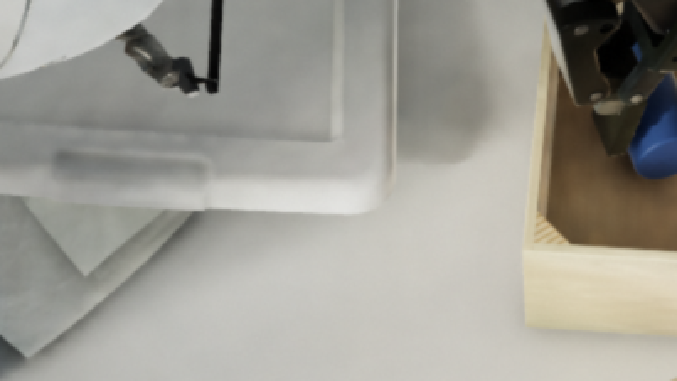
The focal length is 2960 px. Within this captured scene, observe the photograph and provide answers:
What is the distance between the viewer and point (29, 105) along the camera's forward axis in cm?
113.9

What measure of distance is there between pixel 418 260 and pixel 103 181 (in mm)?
133

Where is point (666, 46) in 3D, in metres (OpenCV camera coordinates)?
(0.120, -0.053, 1.084)

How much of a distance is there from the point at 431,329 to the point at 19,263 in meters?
0.17

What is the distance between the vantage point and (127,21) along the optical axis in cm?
75.8

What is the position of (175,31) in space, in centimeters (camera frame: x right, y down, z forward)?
(-6.4, -6.3, 116.9)

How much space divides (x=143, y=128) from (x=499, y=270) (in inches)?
5.91

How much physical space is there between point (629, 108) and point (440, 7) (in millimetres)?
131

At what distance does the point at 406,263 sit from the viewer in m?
1.17

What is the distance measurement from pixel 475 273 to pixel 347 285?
0.05 metres

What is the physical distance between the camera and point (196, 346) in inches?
45.48

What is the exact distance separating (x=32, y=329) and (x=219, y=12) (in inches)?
12.15

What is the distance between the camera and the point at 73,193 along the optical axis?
3.674ft

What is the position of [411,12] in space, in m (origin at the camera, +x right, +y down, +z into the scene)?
(0.030, -0.073, 1.226)

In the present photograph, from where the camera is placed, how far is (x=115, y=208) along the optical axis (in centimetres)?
117.6

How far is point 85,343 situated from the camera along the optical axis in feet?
3.81

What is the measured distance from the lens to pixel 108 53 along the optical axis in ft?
3.80

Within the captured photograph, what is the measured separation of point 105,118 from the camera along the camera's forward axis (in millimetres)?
1138
